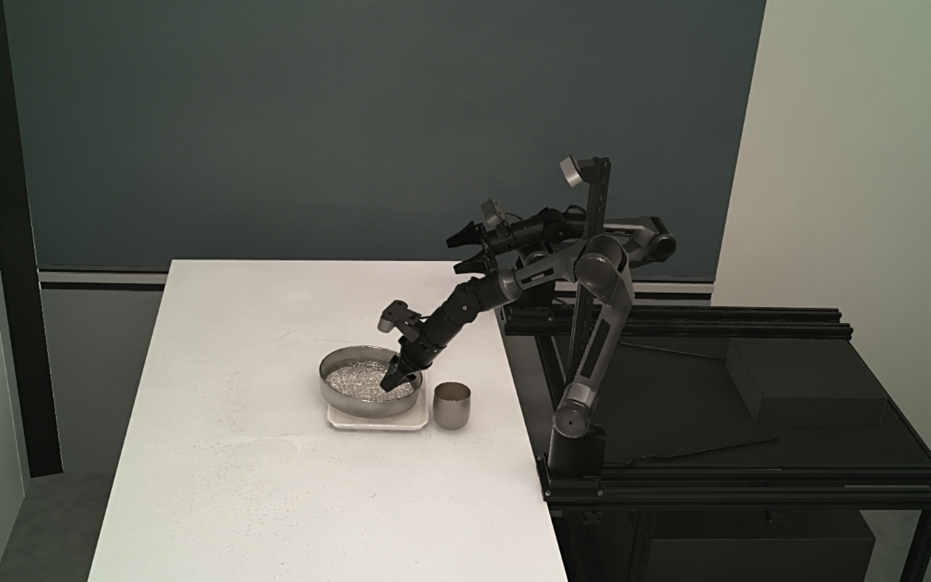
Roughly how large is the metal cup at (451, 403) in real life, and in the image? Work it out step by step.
Real size: about 9.5 cm
Endpoints: (451, 382), (451, 430)
Size in the image = 430 - 382 = 48 px
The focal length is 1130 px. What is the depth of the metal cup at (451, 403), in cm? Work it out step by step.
Distance from the camera = focal length * real size / size in the image = 1130 * 9.5 / 48 = 223.6 cm
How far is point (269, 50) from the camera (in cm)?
267.3
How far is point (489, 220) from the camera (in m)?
2.390
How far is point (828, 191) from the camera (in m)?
2.970
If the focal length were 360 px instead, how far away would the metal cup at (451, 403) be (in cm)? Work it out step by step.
Distance from the camera = focal length * real size / size in the image = 360 * 9.5 / 48 = 71.2 cm
